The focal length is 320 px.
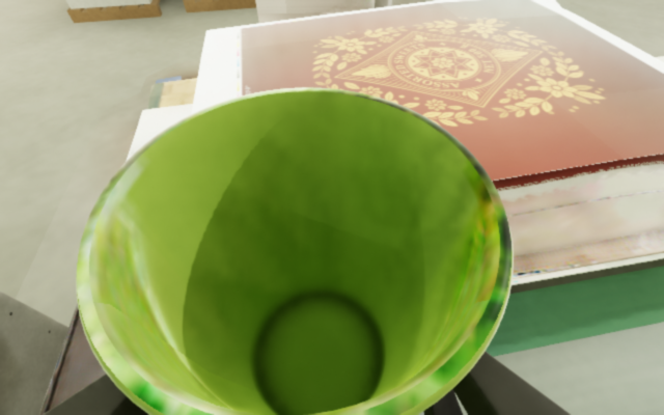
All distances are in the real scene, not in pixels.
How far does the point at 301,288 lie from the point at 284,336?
21 millimetres

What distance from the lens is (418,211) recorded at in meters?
0.082

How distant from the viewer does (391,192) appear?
8.8 cm

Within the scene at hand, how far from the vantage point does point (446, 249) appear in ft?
0.237

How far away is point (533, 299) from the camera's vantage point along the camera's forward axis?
345 millimetres

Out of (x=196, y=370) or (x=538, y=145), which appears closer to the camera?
(x=196, y=370)

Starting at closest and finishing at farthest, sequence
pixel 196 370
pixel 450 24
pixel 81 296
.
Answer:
pixel 81 296 < pixel 196 370 < pixel 450 24

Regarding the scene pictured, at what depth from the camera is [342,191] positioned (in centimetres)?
9.9

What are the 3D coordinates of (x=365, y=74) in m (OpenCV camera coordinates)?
(0.037, -0.148, 0.353)

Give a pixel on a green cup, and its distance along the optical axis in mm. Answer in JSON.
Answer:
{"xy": [311, 199], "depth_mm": 104}

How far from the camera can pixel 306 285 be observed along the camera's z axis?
0.143m

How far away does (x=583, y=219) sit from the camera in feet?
0.989

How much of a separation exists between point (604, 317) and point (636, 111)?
0.681 feet

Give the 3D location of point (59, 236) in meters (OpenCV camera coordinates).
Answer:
(-1.239, 0.130, 1.450)

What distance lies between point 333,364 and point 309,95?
10.6cm

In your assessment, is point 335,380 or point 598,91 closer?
point 335,380

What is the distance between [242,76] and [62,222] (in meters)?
1.638

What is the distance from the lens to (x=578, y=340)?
318 mm
